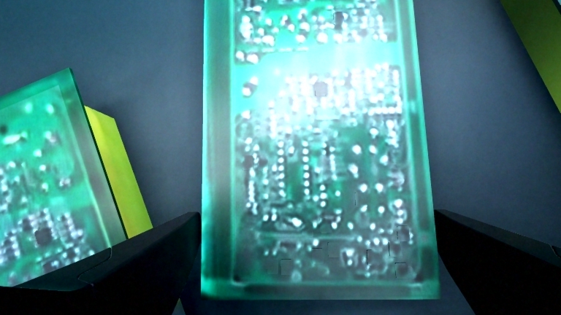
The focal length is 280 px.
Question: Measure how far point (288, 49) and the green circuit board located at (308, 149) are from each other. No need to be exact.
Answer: Approximately 4 cm

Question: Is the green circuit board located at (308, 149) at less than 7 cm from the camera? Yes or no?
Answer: No

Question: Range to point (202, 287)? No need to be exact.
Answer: Approximately 10 cm

